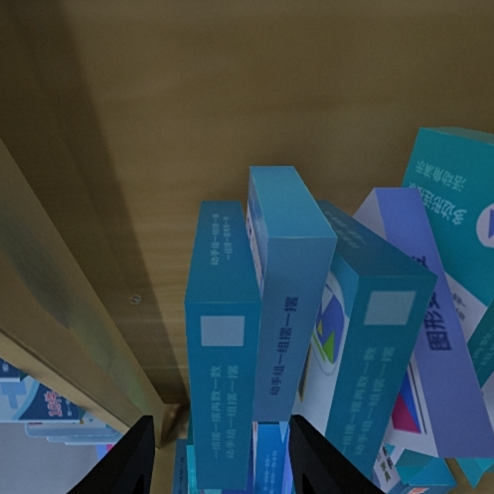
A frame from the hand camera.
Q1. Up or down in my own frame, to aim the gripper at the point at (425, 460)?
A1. down

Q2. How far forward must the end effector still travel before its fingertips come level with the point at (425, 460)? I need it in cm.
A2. 5.6 cm

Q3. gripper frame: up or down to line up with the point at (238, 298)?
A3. up

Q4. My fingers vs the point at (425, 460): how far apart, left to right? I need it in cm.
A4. right 11.7 cm

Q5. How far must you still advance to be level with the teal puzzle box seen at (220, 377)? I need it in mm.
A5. 25 mm

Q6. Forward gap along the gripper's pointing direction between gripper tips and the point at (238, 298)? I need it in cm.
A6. 2.0 cm

